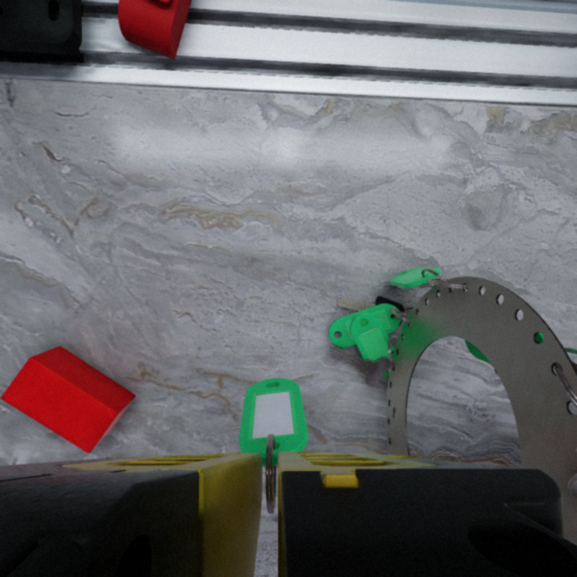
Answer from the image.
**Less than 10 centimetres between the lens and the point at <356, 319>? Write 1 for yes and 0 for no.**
0

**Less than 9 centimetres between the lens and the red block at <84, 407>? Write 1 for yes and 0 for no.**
0

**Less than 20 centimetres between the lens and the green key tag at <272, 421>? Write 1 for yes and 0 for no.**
1

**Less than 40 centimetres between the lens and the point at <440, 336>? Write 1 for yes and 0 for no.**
1

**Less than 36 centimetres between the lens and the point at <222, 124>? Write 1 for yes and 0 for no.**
1

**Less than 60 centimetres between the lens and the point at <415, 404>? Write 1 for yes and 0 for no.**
1

